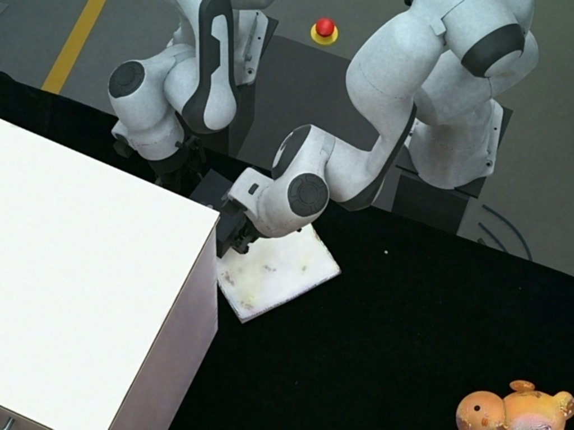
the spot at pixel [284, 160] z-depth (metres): 2.56
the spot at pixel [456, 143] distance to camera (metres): 2.82
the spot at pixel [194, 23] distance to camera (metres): 2.49
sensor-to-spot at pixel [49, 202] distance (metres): 2.30
